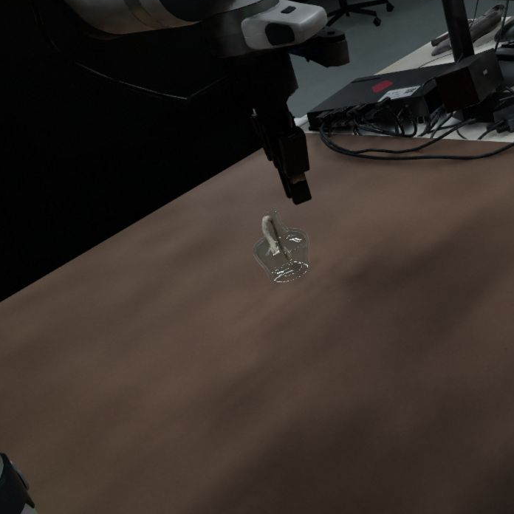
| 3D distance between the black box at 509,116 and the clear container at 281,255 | 0.5 metres |
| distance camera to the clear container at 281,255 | 1.2 metres |
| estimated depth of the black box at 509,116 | 1.5 metres |
